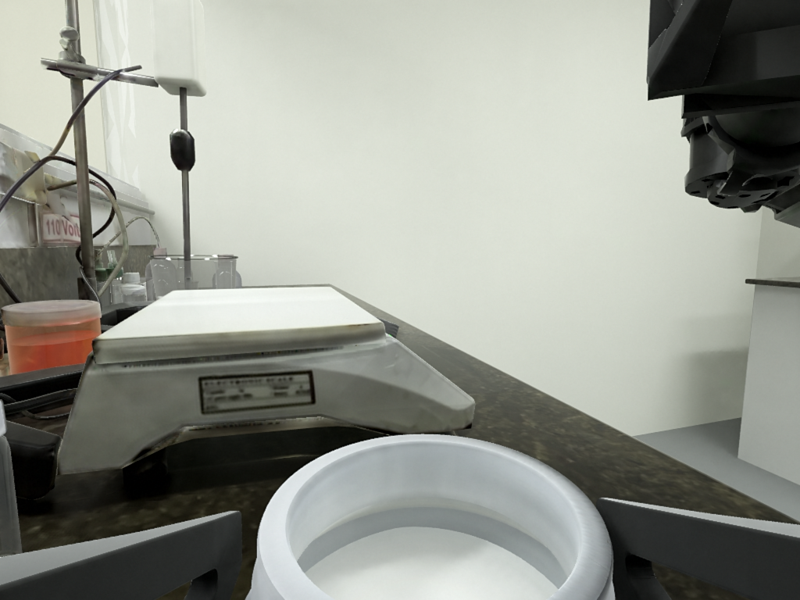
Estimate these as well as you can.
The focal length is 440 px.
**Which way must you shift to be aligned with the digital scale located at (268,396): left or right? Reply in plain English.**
The digital scale located at (268,396) lies to the gripper's left.

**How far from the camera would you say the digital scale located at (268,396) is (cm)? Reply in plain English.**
Along the camera's viewing axis, the digital scale located at (268,396) is 30.0 cm out.

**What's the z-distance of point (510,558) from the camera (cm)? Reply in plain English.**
The camera is separated from point (510,558) by 13.2 cm.

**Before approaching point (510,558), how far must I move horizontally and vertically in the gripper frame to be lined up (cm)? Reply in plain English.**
The sideways and vertical offset from the gripper's axis to point (510,558) is 2.8 cm to the right and 2.0 cm down.

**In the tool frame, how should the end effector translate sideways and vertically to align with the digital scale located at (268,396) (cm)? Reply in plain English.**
In the gripper's own frame, pointing the fingers straight at the digital scale located at (268,396) calls for a shift of 9.4 cm to the left and 1.4 cm down.

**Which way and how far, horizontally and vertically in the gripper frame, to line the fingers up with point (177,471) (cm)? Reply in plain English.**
The in-plane displacement from the gripper axis to point (177,471) amounts to 16.7 cm to the left and 7.5 cm down.

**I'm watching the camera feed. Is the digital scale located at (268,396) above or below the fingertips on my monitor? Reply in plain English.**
The digital scale located at (268,396) appears above the fingertips in the image.

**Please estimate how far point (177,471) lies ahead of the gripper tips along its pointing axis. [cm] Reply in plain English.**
Along the gripper's pointing direction, point (177,471) lies ahead of the fingertips by 21.0 cm.

